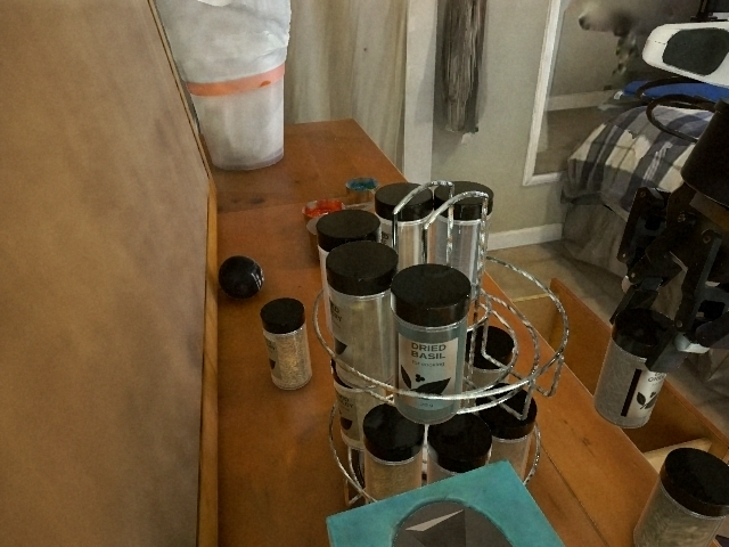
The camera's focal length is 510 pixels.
Estimate the camera's range to the wire spice rack at 469,383. Use inches. Answer: It's about 13.3 inches away.
I'd like the distance from the camera to point 428,152. Use inches. Answer: Close to 83.0 inches.
Please determine whether point 530,79 is closer to the camera than the white bin at 246,67. Answer: no
Would you say point 19,519 or point 445,178 is farther from the camera? Answer: Looks like point 445,178.
Compute the depth of point 248,356 in camera coordinates. Use inches. Answer: Looks like 22.8 inches.
The wire spice rack at 469,383 to the white bin at 246,67, how far? Use inches. Answer: That's roughly 32.3 inches.
What's the depth to point 714,448? Use inches. Answer: Estimated at 24.3 inches.
does point 275,324 sit further than 30 inches away from the lens Answer: no
